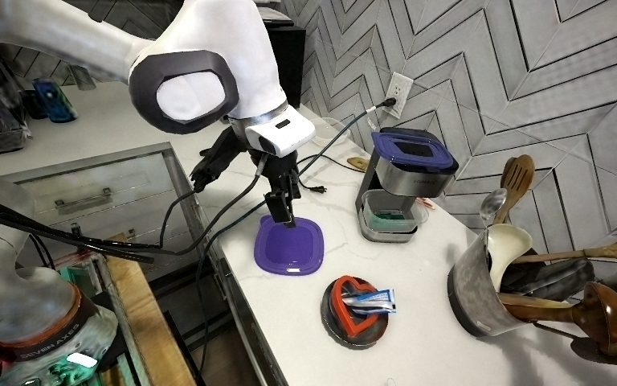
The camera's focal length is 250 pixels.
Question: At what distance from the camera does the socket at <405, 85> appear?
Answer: 74.6 cm

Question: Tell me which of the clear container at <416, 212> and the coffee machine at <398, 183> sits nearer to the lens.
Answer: the coffee machine

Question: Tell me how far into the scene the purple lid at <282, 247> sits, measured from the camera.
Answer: 61.0 cm

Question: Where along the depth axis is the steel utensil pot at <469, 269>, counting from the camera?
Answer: 50.0 cm

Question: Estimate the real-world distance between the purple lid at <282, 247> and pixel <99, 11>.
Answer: 128.5 cm

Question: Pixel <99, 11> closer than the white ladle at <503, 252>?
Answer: no

